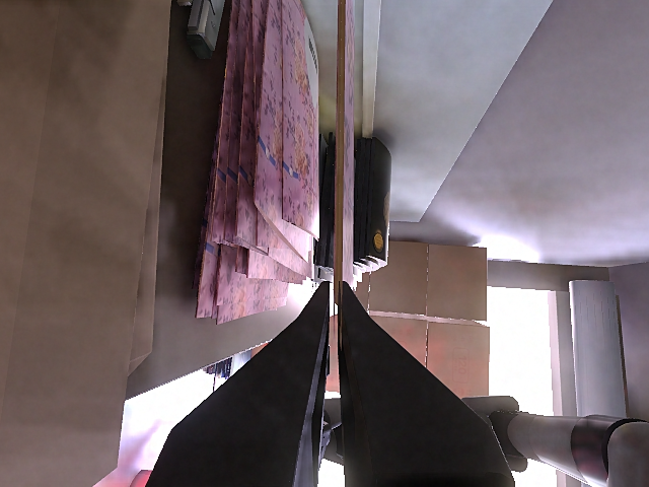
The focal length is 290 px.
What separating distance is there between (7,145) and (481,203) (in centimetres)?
162.5

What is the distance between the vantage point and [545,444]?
0.401 meters

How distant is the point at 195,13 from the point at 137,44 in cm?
11.7

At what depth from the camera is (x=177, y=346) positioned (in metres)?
0.324

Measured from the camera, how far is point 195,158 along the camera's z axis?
1.098ft

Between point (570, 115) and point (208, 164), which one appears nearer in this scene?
point (208, 164)

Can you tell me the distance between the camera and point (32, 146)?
16.4 centimetres

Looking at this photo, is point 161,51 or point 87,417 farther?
point 161,51

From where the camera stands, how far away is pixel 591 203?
4.289ft

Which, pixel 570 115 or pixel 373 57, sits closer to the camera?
pixel 373 57

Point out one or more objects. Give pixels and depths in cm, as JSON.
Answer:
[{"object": "pink floral paper sheet", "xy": [344, 263], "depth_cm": 18.1}]

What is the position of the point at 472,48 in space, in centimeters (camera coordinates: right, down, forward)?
(29.5, -38.7, 56.1)

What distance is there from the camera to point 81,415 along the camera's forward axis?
0.652ft

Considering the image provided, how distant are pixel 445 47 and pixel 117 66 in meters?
0.590

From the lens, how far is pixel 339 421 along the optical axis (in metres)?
0.375

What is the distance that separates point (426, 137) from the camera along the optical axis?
0.886 metres

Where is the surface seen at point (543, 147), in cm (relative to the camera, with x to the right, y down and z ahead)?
(71.0, -31.1, 90.1)

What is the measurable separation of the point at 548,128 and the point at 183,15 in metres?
0.941
